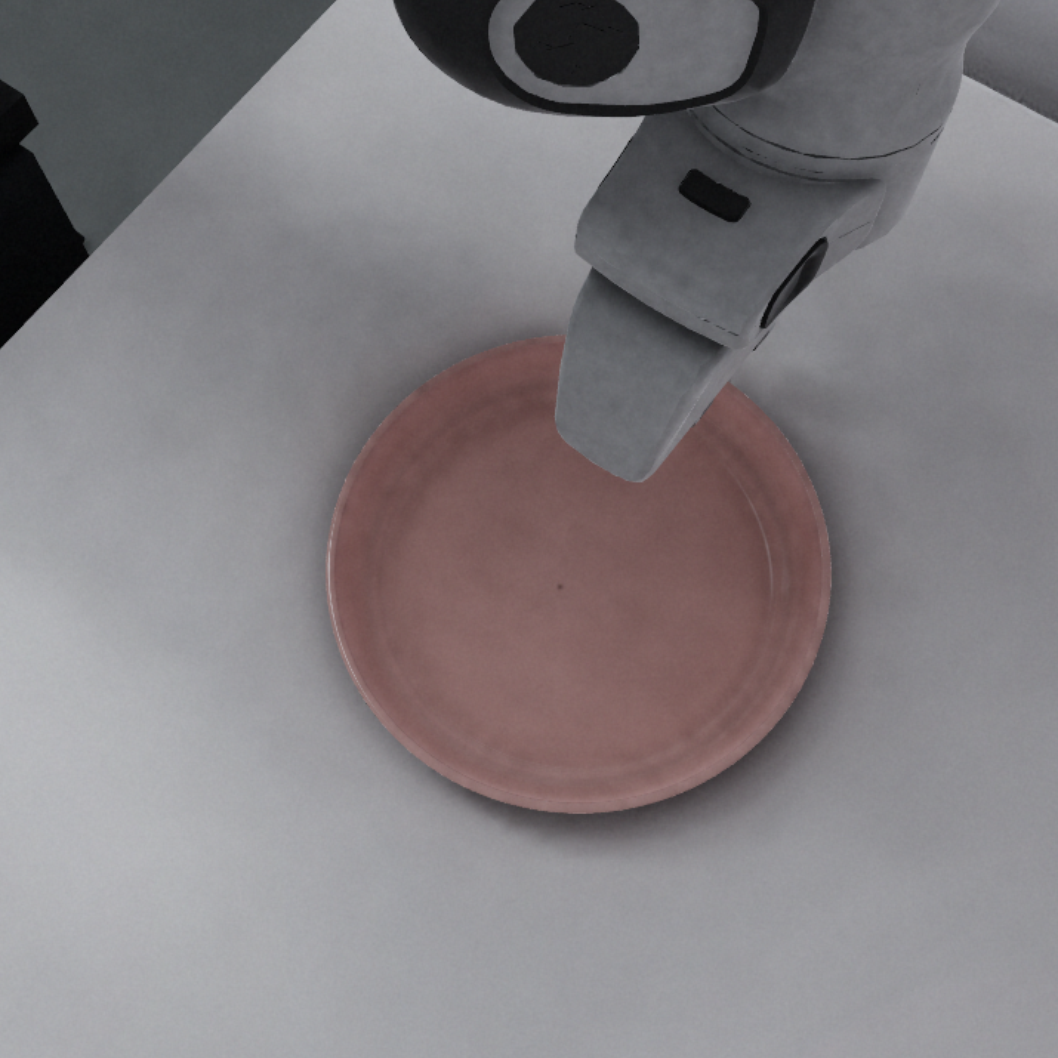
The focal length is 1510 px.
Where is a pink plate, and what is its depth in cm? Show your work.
Location: (696, 600)
Edges: (334, 510), (817, 651)
Size in the image = √((817 − 334)² + (651 − 510)²) = 503 px
Real size ≈ 19.6 cm
Depth = focal length × real size ÷ size in the image = 1510 × 19.6 ÷ 503 = 58.8 cm
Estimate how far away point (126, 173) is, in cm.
159.3
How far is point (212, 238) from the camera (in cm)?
67.9
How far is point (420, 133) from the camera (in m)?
0.702
